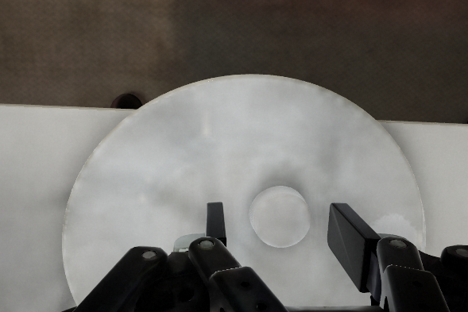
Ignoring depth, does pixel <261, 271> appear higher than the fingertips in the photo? no
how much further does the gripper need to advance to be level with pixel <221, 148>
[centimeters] 0.9 centimeters
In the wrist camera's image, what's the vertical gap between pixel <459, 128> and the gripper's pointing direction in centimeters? 4.0 centimeters up
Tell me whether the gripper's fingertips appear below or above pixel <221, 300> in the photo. above
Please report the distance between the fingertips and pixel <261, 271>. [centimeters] 3.8 centimeters
